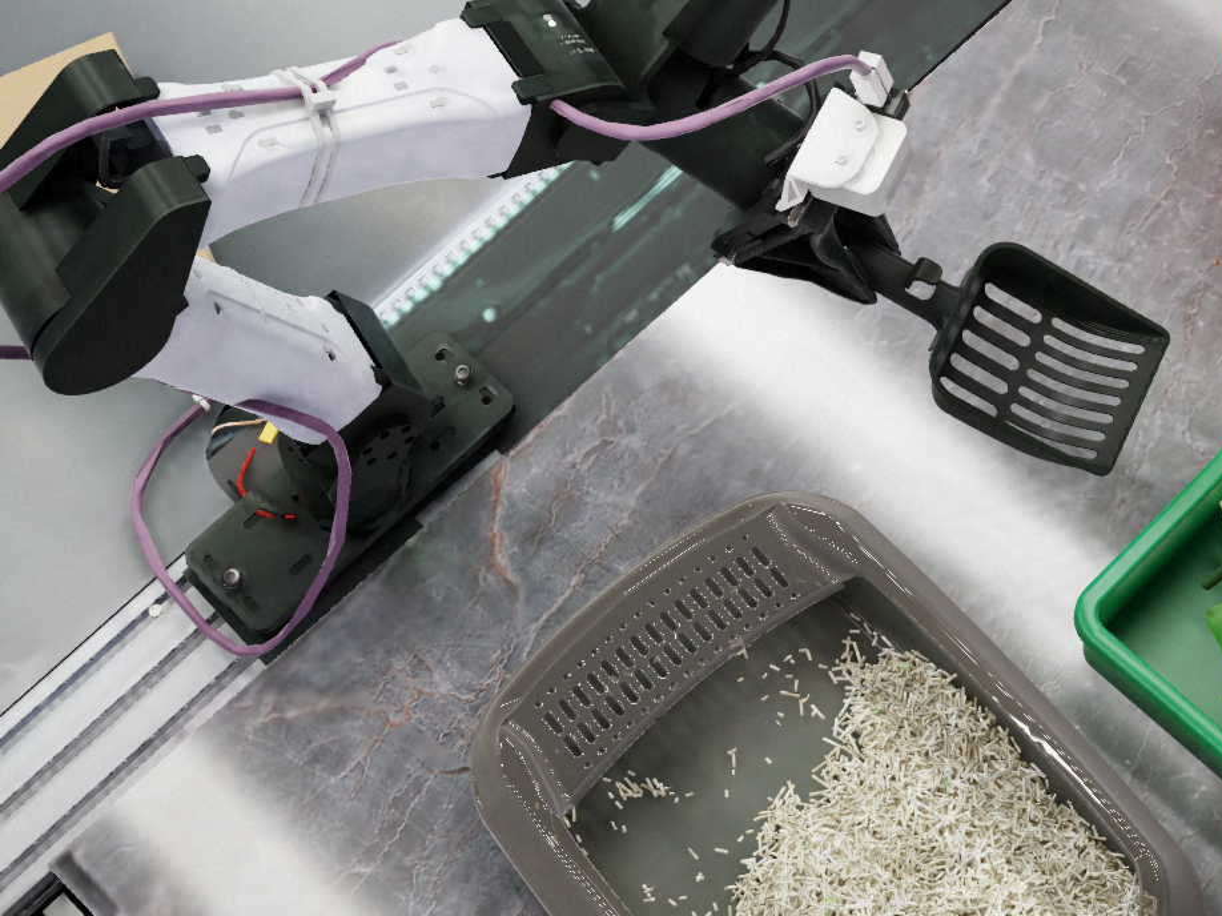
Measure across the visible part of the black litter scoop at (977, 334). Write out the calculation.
True size: about 10.2 cm
Opposite edges: (939, 407), (1024, 246)
Apparent size = sqrt((1024 - 939)^2 + (407 - 246)^2) = 182 px
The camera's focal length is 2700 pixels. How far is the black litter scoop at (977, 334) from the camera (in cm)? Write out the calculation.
Depth = focal length * true size / apparent size = 2700 * 10.2 / 182 = 151.3 cm
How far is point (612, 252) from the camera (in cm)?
160.6
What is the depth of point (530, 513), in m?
1.536
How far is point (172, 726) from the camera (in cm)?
151.1
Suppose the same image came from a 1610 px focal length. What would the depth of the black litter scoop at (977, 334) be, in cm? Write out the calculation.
Depth = focal length * true size / apparent size = 1610 * 10.2 / 182 = 90.2 cm
